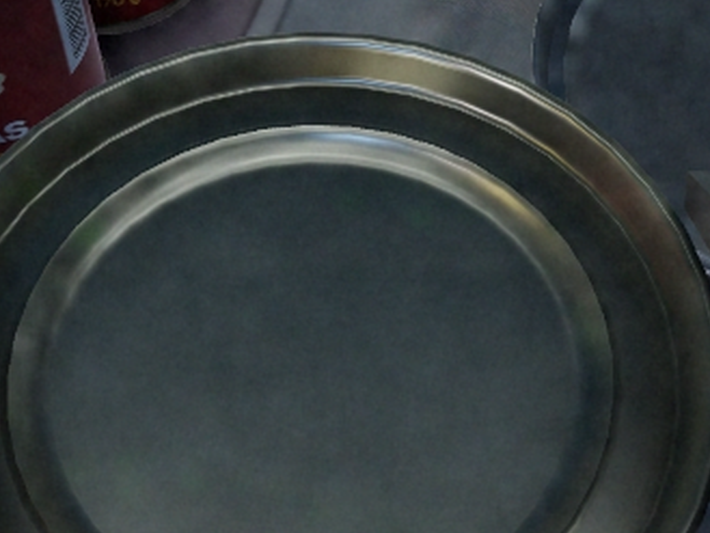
[request] camera to the spot at pixel 361,130 distance pls
Answer in m. Digits only.
[reply] 0.121
[request] Does the spot at pixel 501,117 fall at a range of less than 0.3 meters from the camera? Reply YES or NO.
[reply] YES
[request] What is the depth value of the spot at pixel 305,221, in m? Digits only.
[reply] 0.118
[request] What's the as-the-crow-flies distance from the spot at pixel 44,419 to the spot at pixel 618,350, in m? Digits only.
[reply] 0.039
[request] Quick check: how far is the spot at pixel 305,221 from the spot at pixel 583,160, in m? Digits only.
[reply] 0.020
[request] please estimate depth for the spot at pixel 583,160
Answer in m. Digits only.
[reply] 0.118
[request] Report the point-to-point distance between the spot at pixel 426,277 and the spot at pixel 361,130. Answer in m. Digits only.
[reply] 0.013
[request] Along the viewing direction, how far away is the spot at pixel 44,419, in m? Digits only.
[reply] 0.110
